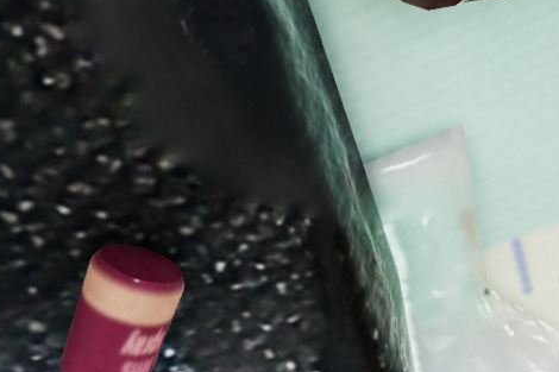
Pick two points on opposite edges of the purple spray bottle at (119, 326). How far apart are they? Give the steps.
Actual size ≈ 2.9 cm
Edge pixels: (75, 311), (162, 341)
Size in pixels = sqrt((162 - 75)^2 + (341 - 311)^2) = 92 px
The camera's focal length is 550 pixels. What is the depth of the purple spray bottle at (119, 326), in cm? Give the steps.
Distance = focal length * actual size / size in pixels = 550 * 2.9 / 92 = 17.3 cm
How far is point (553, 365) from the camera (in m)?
0.269
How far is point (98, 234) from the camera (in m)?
0.191
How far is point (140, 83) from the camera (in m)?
0.176
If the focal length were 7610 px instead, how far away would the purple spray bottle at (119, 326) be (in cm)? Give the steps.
Distance = focal length * actual size / size in pixels = 7610 * 2.9 / 92 = 239.9 cm
